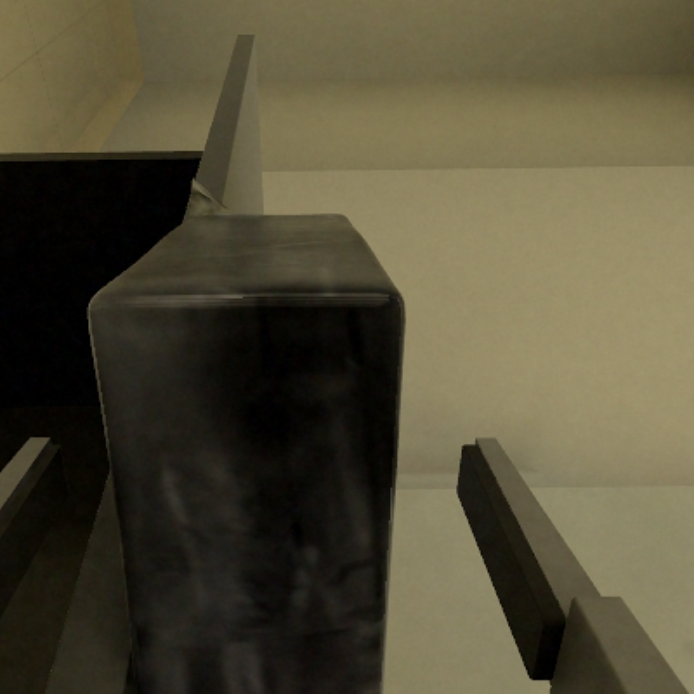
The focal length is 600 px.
Relative to the hand, does the surface at (328, 219) fall on the left or right?

Right.

What is the depth gap between the gripper fingertips and the surface at (294, 240), along the approach direction only? No need to be exact.

3 centimeters.

What left/right and up/down correction puts the surface at (294, 240) dead ahead of the jaws? No need to be exact.

1 centimeter right, 4 centimeters up.

How far away is the surface at (222, 245) from the hand's fingertips? No need to be exact.

5 centimeters.

From the tips of the fingers, how far forward along the approach axis is the surface at (328, 219)? No need to be exact.

7 centimeters.

